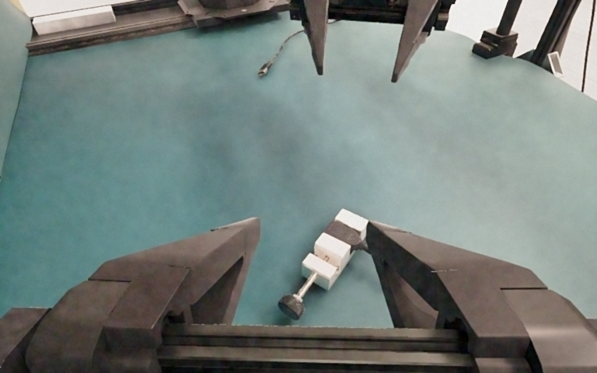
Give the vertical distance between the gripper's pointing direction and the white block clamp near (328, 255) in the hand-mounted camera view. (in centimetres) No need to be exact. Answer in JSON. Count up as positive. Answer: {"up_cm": -8}
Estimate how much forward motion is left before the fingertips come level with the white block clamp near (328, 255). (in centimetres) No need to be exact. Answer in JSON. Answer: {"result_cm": 8}
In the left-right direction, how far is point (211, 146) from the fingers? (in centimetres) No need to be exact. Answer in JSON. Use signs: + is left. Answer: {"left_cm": 12}
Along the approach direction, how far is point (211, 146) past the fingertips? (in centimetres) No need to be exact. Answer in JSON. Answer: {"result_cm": 25}
